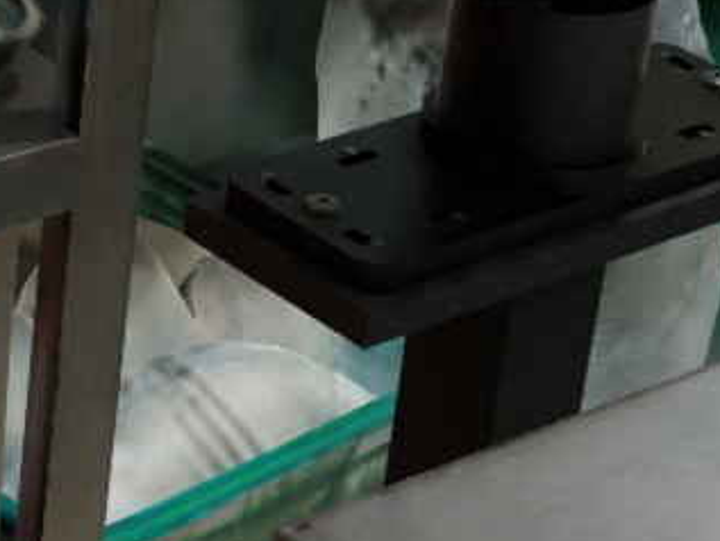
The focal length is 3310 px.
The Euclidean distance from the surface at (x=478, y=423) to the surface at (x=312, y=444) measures 758 mm.
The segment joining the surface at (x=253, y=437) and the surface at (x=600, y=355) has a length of 285 mm.
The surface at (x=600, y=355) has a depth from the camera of 2002 mm.
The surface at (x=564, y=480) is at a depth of 869 mm.
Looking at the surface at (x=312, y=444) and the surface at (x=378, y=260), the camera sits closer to the surface at (x=378, y=260).
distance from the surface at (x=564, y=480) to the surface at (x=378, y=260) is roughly 106 mm
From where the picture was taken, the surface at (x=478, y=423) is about 1041 mm away.
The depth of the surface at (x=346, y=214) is 966 mm.
